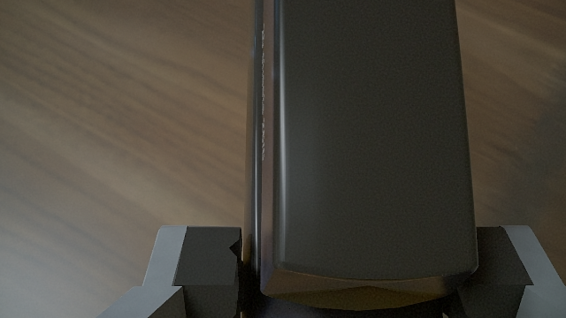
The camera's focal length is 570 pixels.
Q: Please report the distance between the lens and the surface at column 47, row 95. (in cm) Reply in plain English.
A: In camera coordinates, the surface at column 47, row 95 has a depth of 27.9 cm.
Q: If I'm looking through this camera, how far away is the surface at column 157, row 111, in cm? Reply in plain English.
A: The surface at column 157, row 111 sits 27.5 cm from the camera.
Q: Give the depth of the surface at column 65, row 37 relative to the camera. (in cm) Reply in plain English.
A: From where the picture was taken, the surface at column 65, row 37 is about 29.4 cm away.
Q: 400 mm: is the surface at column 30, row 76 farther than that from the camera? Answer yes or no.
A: No
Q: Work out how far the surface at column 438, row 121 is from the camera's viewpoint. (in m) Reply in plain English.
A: Seen from the camera, the surface at column 438, row 121 lies at a depth of 0.082 m.
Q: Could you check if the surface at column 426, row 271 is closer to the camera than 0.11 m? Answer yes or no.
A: Yes
